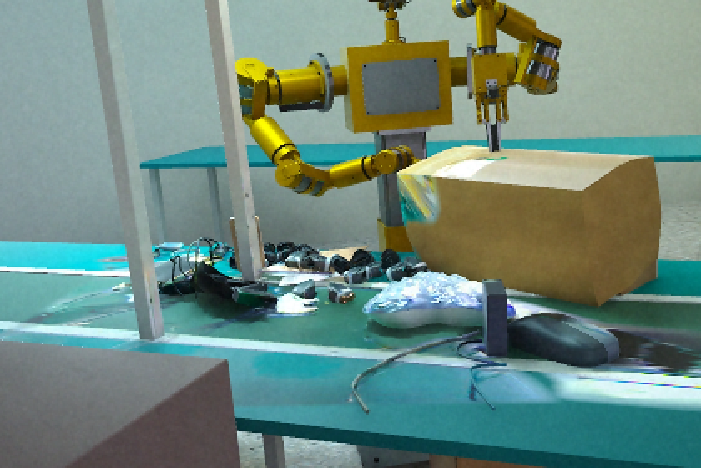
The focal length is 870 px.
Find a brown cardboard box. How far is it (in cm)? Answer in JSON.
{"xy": [603, 241], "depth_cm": 186.6}
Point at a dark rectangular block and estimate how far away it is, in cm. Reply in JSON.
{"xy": [499, 315], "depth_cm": 162.1}
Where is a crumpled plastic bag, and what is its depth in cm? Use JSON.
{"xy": [409, 296], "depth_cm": 184.2}
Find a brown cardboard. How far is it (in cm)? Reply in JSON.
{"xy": [653, 268], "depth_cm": 203.9}
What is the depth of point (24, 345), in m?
1.465
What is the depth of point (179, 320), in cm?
201.4
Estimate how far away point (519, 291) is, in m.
2.028
